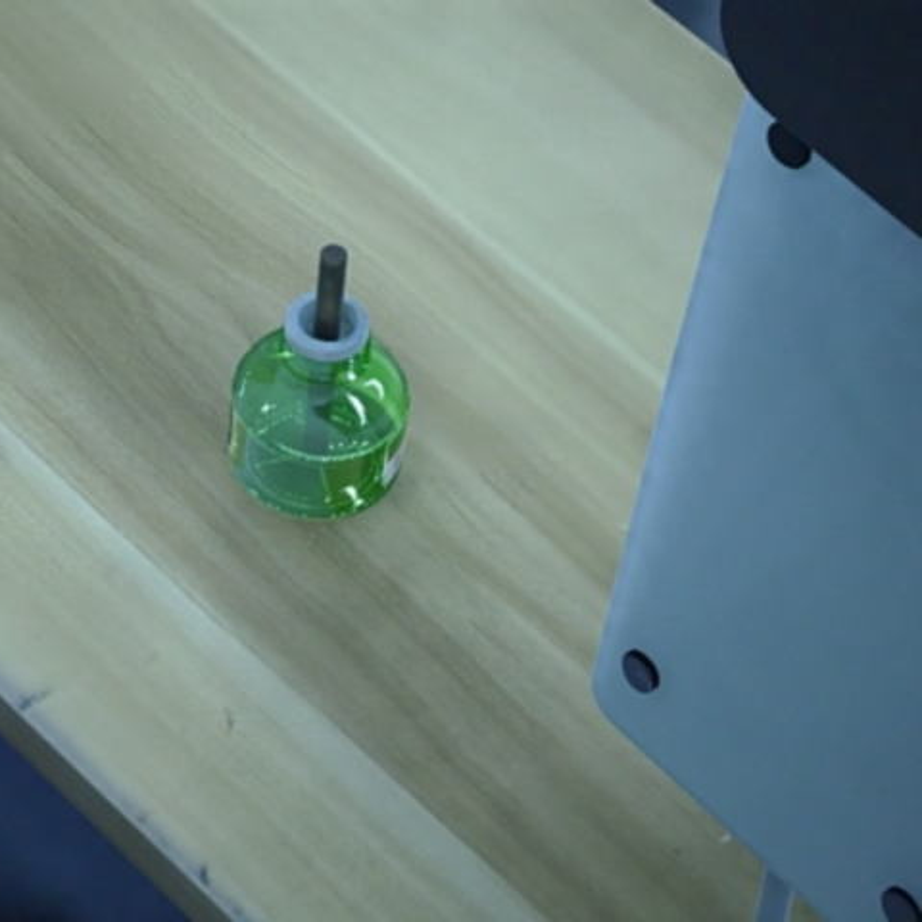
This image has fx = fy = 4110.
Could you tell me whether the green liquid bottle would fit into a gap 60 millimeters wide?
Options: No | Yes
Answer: Yes
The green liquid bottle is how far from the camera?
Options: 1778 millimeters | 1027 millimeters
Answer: 1027 millimeters
